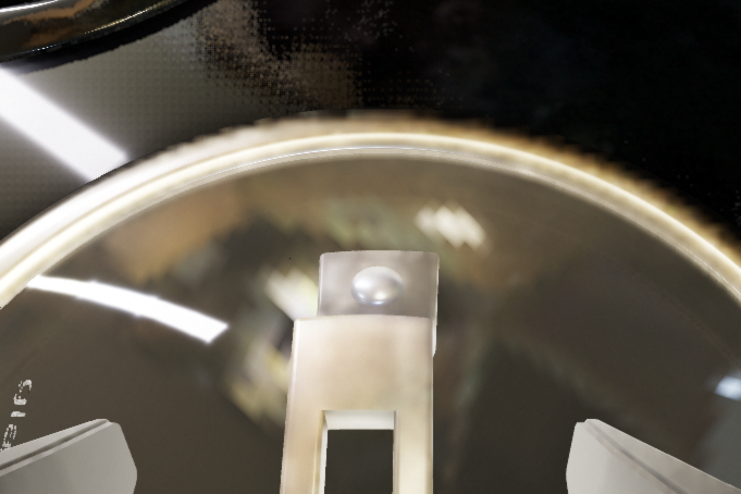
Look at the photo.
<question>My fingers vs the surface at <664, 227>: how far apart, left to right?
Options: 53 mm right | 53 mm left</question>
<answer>53 mm right</answer>
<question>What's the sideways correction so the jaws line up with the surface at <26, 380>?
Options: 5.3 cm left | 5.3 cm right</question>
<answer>5.3 cm left</answer>
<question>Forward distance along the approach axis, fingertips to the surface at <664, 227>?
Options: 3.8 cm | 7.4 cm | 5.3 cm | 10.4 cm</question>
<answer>5.3 cm</answer>
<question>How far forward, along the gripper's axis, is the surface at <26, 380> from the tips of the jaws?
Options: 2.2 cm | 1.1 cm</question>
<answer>2.2 cm</answer>
